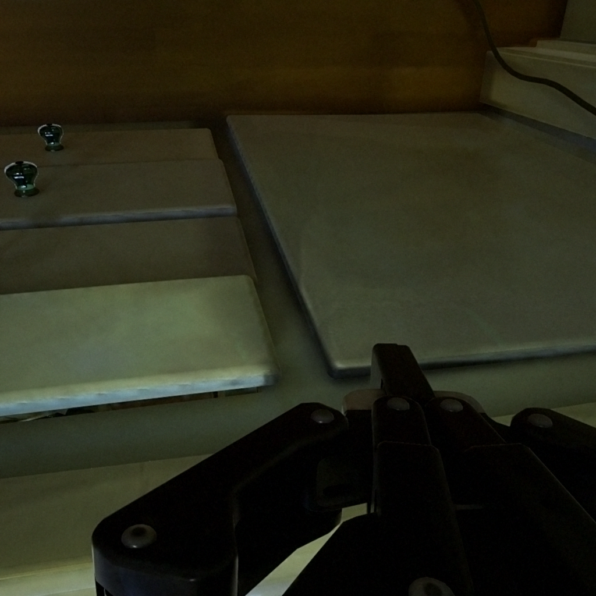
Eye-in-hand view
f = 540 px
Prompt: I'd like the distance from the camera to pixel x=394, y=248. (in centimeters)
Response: That's 49.0 cm.

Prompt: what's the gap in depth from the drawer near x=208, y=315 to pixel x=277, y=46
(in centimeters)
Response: Approximately 60.9 cm.

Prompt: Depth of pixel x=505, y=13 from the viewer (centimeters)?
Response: Approximately 102.5 cm.

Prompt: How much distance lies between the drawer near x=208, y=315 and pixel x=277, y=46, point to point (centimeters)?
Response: About 76.4 cm, straight-line.

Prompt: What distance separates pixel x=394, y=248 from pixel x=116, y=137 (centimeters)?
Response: Looks like 54.8 cm.

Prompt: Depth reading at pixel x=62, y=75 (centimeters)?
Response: Roughly 91.7 cm from the viewpoint.

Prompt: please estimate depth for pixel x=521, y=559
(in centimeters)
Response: Around 8.4 cm.

